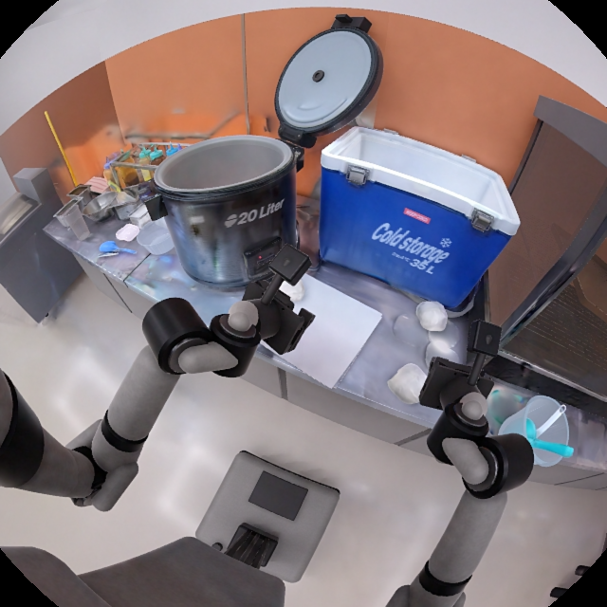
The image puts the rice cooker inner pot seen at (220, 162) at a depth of 0.745 m.
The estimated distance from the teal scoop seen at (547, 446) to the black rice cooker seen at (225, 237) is 0.905 m.
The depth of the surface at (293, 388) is 0.968 m.
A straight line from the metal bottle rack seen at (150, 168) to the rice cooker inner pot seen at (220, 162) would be 0.327 m long.
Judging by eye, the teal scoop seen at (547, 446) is 0.371 m from the camera.
